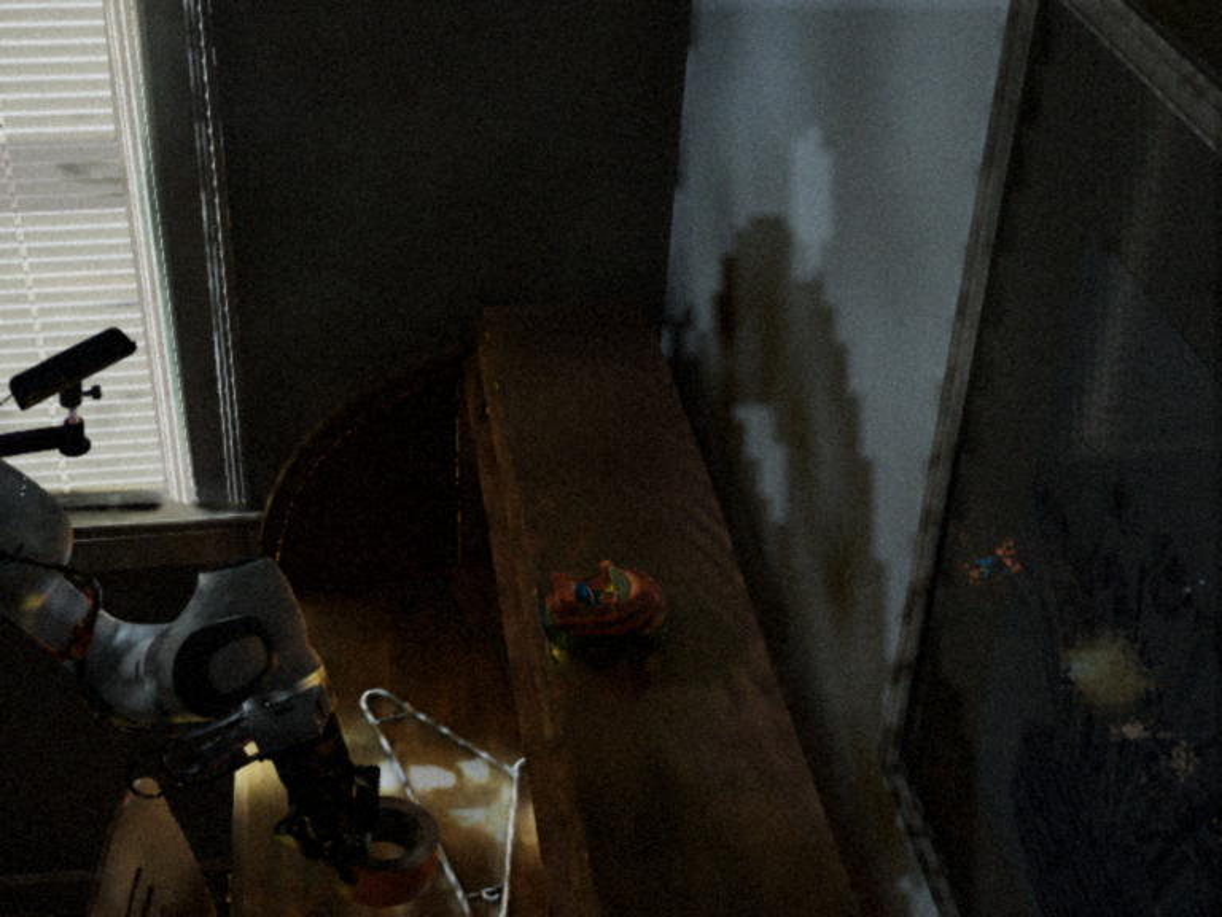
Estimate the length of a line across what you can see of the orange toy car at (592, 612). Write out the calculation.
Actual span ≈ 12.4 cm
Edge pixels: (539, 617), (666, 607)
Span in the image = √((666 − 539)² + (617 − 607)²) = 127 px
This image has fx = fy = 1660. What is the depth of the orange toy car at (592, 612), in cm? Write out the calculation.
Depth = focal length × actual span ÷ span in the image = 1660 × 12.4 ÷ 127 = 162.1 cm
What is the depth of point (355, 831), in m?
1.701
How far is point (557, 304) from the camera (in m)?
2.174
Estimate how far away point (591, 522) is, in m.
1.789
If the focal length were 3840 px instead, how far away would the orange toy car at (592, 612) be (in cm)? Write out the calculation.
Depth = focal length × actual span ÷ span in the image = 3840 × 12.4 ÷ 127 = 374.9 cm
